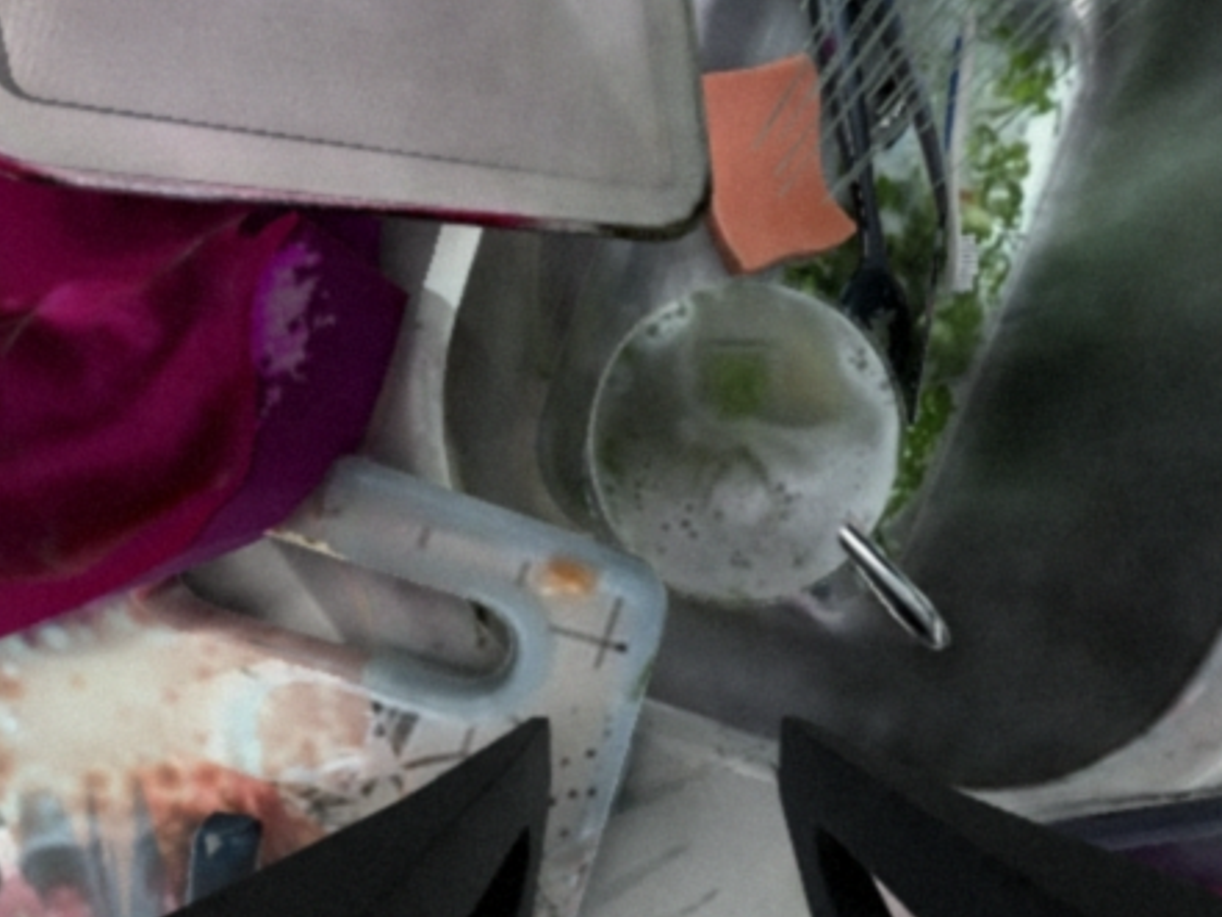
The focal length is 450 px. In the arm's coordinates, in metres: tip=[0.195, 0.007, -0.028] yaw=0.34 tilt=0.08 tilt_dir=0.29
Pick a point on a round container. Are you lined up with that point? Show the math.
Round container: pixel (791, 403)
Spot straight below the gripper: (640, 637)
Gap right in the image ≈ 0.094 m
Gap up in the image ≈ 0.068 m
Image right, in the arm's axes = (cos(yaw), sin(yaw)) = (cos(0.34), sin(0.34)) = (0.943, 0.333)
Image up, in the arm's axes = (-sin(yaw), cos(yaw)) = (-0.333, 0.943)
Move = gap right × image right + gap up × image up = 0.094 × (0.943, 0.333) + 0.068 × (-0.333, 0.943) = (0.066, 0.095) m
Target = tip + move = (0.195, 0.007) + (0.066, 0.095) = (0.261, 0.102) m
Length of the move = √(0.066² + 0.095²) = 0.116 m
Lined up (within 0.02 m)? 0.116 ≥ 0.02, so no
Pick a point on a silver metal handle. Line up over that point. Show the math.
Silver metal handle: pixel (863, 549)
Spot straight below the gripper: (640, 637)
Gap right in the image ≈ 0.135 m
Gap up in the image ≈ -0.012 m (measured in the arm's xy plane; from this camera angle, the point appears above the landing spot)
Image right, in the arm's axes = (cos(yaw), sin(yaw)) = (cos(0.34), sin(0.34)) = (0.943, 0.333)
Image up, in the arm's axes = (-sin(yaw), cos(yaw)) = (-0.333, 0.943)
Move = gap right × image right + gap up × image up = 0.135 × (0.943, 0.333) + (-0.012) × (-0.333, 0.943) = (0.131, 0.034) m
Target = tip + move = (0.195, 0.007) + (0.131, 0.034) = (0.326, 0.041) m
Length of the move = √(0.131² + 0.034²) = 0.135 m
Lined up to begin with (within 0.02 m)? 0.135 ≥ 0.02, so no
